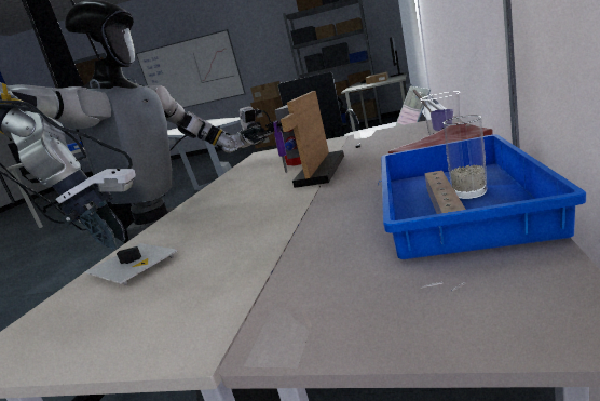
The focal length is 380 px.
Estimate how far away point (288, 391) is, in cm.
43.7
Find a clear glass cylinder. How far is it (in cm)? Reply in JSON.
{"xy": [464, 132], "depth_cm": 60.6}
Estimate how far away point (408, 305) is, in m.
0.419
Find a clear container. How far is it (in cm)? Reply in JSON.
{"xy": [449, 103], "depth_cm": 103.4}
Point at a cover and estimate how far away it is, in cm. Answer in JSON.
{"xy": [140, 257], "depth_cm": 68.4}
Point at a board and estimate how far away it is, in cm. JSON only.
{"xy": [304, 135], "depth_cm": 93.0}
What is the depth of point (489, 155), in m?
0.781
